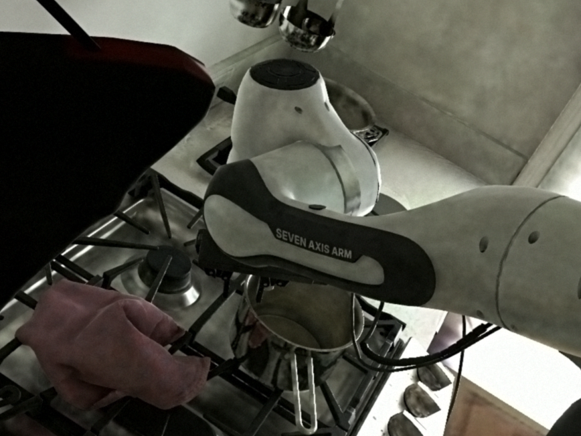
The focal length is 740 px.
- What is the distance between the camera and the hanging ladle at (295, 35) in inches?
- 38.8 in
- What's the actual width of the pink cloth at (128, 335) in inches?
- 8.9 in
- Estimate the true distance between the pink cloth at (128, 335) and the hanging ladle at (295, 35). (in inches)
- 17.6 in
